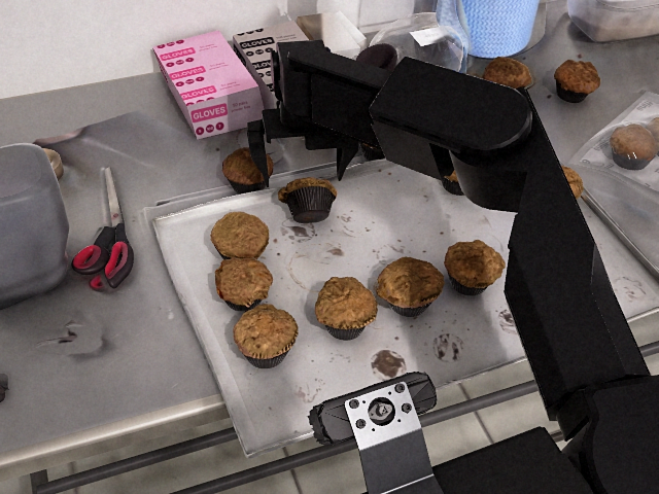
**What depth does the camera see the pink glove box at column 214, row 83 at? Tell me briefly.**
1321 mm or so.

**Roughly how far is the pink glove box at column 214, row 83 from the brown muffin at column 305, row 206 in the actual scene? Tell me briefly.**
Just about 304 mm.

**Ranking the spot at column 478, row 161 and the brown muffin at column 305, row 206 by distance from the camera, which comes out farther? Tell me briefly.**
Farther: the brown muffin at column 305, row 206

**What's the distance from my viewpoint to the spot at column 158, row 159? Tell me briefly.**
1284 mm, roughly.

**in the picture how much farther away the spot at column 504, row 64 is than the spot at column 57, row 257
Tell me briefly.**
Around 309 mm, I think.

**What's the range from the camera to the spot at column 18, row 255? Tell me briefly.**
The camera is 1032 mm from the spot at column 18, row 255.

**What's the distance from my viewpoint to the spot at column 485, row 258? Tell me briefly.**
It's roughly 1078 mm from the lens.

